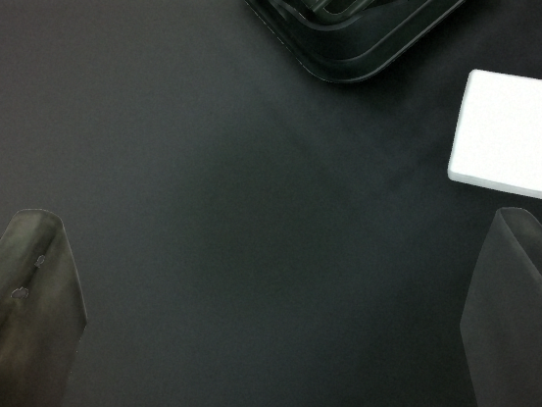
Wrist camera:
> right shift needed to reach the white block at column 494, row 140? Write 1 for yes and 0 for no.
1
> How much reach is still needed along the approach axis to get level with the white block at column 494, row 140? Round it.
That'd be 4 in.
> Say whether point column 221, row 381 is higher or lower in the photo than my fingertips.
In the photo, point column 221, row 381 appears lower than the fingertips.
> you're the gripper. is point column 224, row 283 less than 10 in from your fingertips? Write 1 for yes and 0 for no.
1
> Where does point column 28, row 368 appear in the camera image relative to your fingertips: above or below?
Point column 28, row 368 appears below the fingertips in the camera image.
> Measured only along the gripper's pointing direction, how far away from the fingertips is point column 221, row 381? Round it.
Still 3 in.
